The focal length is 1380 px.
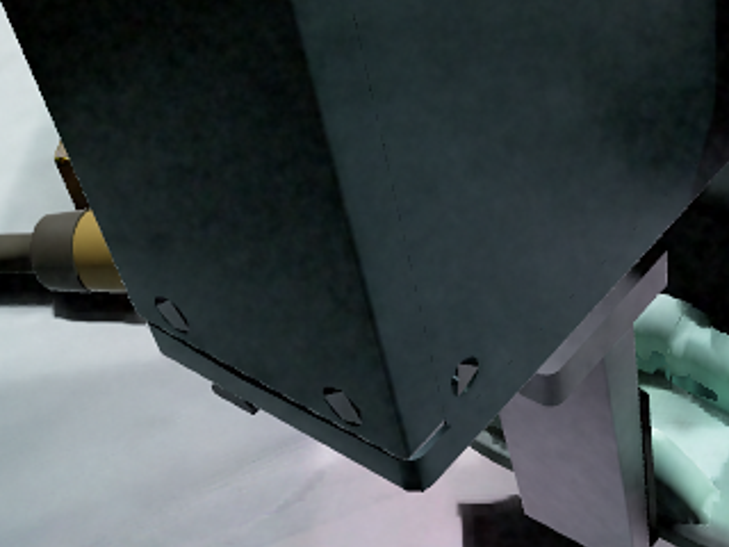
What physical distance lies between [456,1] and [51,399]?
0.232 m

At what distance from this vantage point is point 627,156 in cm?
15.5

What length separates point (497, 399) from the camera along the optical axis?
15.2cm

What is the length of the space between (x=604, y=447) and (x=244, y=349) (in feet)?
0.255

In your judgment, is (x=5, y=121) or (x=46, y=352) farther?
(x=5, y=121)

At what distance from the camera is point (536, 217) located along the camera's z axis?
14.4cm

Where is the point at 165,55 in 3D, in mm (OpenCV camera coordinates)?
(-17, -19, 123)

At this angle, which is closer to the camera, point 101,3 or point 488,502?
point 101,3

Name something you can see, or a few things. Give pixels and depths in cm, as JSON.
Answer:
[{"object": "chisel", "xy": [58, 251], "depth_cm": 34.3}]

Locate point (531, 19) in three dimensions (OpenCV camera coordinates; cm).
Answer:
(1.6, -2.4, 13.1)

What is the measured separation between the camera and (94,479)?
1.018ft

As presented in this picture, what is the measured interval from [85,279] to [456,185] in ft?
0.746

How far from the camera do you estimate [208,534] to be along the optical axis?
0.293 meters

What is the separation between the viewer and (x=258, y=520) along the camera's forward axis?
0.962 ft

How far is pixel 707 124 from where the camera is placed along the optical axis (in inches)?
6.59

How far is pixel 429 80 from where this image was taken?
0.399 ft

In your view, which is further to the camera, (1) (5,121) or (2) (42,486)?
(1) (5,121)

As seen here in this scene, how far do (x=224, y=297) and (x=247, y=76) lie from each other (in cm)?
3.7
